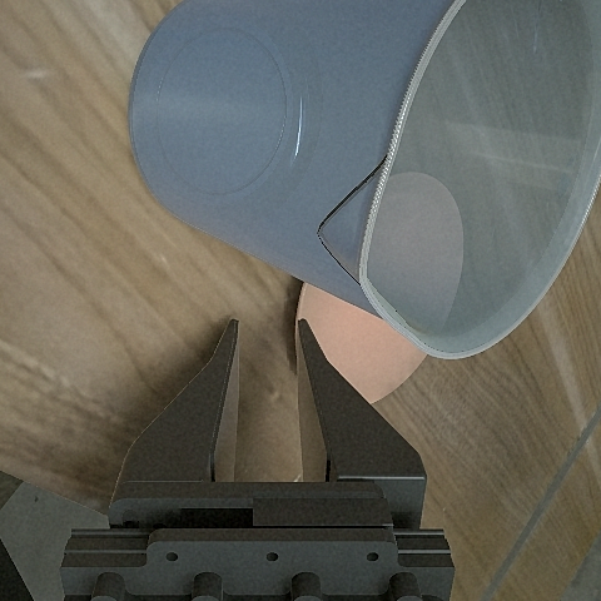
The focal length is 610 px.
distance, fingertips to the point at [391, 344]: 0.09 m
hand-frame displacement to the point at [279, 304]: Right 0.00 m, then up 0.00 m, then forward 0.02 m
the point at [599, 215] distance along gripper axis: 0.19 m
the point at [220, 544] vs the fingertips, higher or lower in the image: Lower
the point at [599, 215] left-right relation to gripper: Right
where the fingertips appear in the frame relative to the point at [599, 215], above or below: Below
